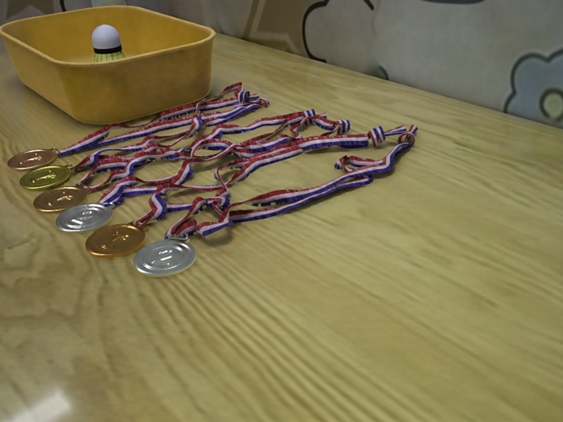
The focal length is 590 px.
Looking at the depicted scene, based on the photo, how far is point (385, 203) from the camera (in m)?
0.407

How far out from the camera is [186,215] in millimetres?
392

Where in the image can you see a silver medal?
[154,259]

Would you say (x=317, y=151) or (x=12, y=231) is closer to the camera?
(x=12, y=231)

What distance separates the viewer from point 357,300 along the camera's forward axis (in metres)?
0.317

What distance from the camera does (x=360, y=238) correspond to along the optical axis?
0.370 metres

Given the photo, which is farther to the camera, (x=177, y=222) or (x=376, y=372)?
(x=177, y=222)

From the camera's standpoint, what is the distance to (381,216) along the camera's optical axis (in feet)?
1.286

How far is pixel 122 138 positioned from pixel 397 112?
0.254 metres

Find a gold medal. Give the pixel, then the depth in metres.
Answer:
[27,182], 0.449 metres

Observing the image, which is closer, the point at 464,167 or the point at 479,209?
the point at 479,209

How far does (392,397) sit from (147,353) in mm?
119

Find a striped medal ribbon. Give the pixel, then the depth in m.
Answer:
(96, 139), 0.506 m

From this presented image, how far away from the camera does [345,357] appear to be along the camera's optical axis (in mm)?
280

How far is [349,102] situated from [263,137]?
125 mm

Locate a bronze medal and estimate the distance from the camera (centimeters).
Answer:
[48, 200], 42.4 centimeters

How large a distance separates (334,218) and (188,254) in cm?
10.1

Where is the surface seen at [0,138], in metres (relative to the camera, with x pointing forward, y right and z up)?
(0.533, -0.256, 0.066)

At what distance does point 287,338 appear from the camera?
0.961 feet

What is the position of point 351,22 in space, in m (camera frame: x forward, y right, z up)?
(0.660, 0.078, 0.213)

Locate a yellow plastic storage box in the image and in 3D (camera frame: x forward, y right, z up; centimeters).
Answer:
(135,90), at (54.2, -13.5, 11.1)

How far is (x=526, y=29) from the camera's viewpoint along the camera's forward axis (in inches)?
19.86
